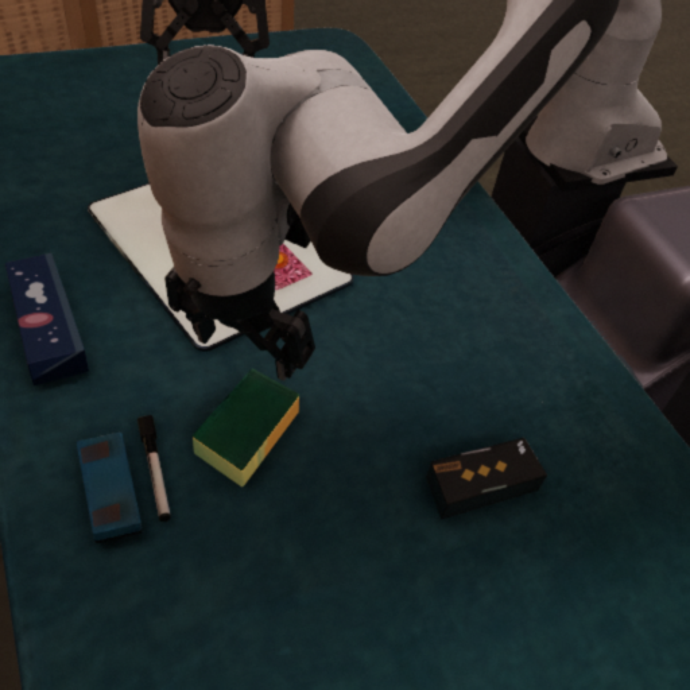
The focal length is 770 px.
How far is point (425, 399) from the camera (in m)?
0.860
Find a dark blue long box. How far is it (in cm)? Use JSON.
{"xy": [43, 326], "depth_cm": 82.4}
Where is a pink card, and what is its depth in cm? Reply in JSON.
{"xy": [290, 275], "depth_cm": 95.7}
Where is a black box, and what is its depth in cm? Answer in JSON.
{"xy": [487, 484], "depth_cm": 75.4}
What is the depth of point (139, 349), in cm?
86.6
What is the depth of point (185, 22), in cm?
87.3
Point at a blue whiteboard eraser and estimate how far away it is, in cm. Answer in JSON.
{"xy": [108, 511], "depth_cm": 70.7}
